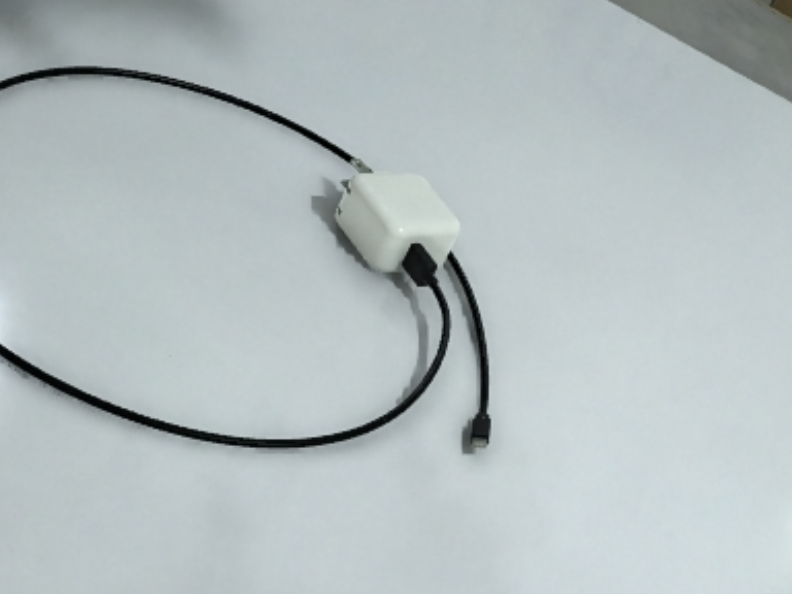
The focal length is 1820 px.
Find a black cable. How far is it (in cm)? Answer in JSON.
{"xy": [417, 394], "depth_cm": 79.0}
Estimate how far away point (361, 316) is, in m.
0.83
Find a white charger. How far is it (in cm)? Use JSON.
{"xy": [380, 219], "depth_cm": 84.6}
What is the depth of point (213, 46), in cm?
94.6
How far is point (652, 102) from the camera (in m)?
1.11
